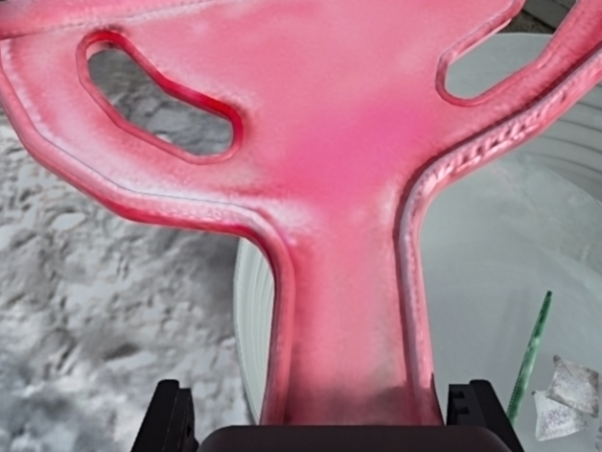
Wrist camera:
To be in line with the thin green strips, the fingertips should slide 3 inches to the right.
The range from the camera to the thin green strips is 12 inches.
